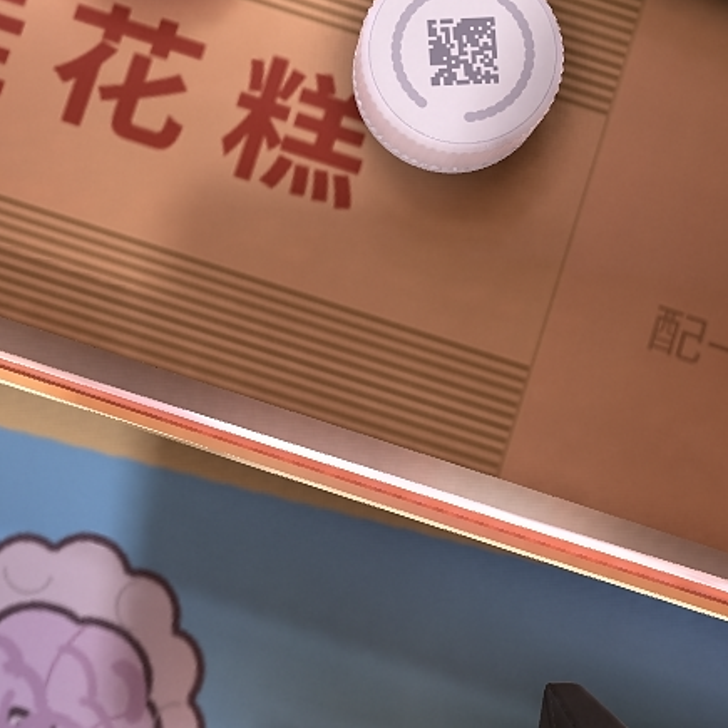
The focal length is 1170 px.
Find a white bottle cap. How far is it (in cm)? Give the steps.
Pixel: (437, 91)
Edges: (358, 39), (558, 89)
Size in the image = sqrt((558 - 358)**2 + (89 - 39)**2) = 206 px
Real size ~ 3.0 cm
Distance = focal length * real size / size in the image = 1170 * 3.0 / 206 = 17.0 cm
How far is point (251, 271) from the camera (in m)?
0.177
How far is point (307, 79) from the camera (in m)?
0.180
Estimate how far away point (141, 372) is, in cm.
17.7
